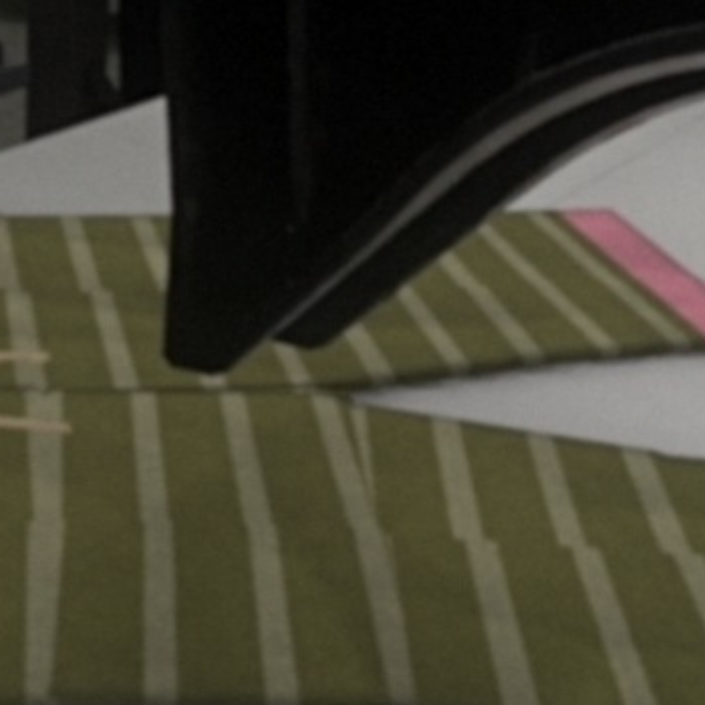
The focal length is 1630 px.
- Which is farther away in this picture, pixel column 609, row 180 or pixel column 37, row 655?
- Pixel column 609, row 180.
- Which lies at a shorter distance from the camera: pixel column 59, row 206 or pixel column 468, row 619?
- Pixel column 468, row 619.
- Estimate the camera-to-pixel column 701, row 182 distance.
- 0.700 metres.
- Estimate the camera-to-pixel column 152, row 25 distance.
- 2.110 metres.
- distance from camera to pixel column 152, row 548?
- 0.387 metres.
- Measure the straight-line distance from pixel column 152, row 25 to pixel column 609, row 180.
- 1.509 metres.
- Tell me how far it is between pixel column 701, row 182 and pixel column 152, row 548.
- 0.387 metres.
